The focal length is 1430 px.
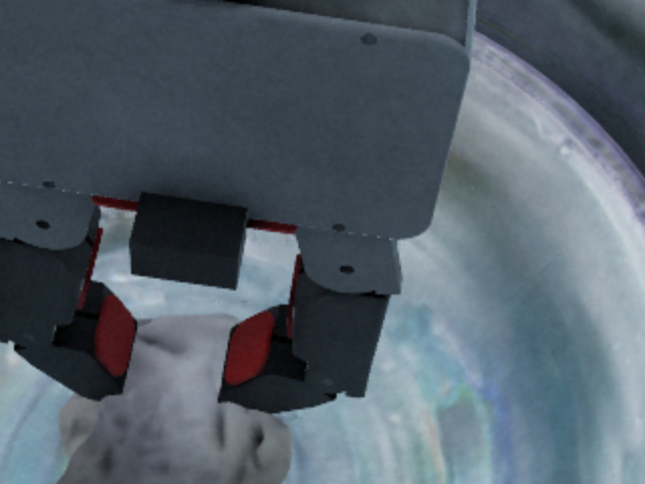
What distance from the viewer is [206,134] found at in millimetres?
499

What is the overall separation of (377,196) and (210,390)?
195 mm

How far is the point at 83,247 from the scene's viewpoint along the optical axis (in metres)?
0.603

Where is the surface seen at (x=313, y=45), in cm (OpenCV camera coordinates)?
(-0.3, -6.2, 45.4)

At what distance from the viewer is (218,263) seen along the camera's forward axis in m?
0.524

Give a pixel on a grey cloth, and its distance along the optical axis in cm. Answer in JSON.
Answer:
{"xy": [184, 386], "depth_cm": 67.1}

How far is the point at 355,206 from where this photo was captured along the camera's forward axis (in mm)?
524

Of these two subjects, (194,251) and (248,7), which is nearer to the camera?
(248,7)

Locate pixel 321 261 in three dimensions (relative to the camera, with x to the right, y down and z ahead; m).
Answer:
(0.000, 0.008, 0.560)

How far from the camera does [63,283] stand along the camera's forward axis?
0.599m

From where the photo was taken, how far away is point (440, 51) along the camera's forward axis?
449 millimetres

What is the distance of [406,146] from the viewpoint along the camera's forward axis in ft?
1.609

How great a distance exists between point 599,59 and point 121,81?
32.7 centimetres

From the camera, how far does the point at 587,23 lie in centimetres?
72.4

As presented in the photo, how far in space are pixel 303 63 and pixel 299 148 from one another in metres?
0.045

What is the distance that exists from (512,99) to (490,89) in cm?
1.4
